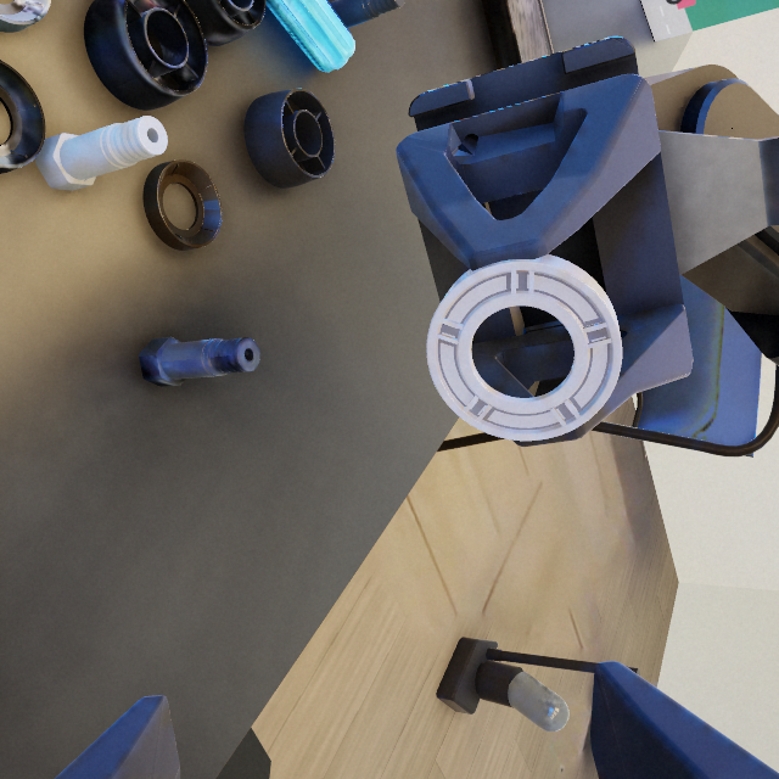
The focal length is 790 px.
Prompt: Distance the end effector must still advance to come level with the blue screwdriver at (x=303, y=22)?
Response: 14.5 in

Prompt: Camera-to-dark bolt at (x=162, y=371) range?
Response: 12.8 in

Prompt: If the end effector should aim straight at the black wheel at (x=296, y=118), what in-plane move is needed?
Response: left by 1.0 in, up by 2.2 in

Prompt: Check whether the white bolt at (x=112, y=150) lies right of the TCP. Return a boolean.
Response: false

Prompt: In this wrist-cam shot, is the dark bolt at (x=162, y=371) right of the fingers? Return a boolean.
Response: false

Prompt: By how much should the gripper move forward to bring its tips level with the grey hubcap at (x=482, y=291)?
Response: 2.8 in

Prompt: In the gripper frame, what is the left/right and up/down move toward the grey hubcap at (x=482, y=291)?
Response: right by 0.9 in, up by 1.5 in

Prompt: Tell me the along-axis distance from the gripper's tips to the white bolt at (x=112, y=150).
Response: 8.4 in

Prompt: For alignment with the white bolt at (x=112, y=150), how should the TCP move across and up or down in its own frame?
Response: left by 3.3 in, up by 2.1 in

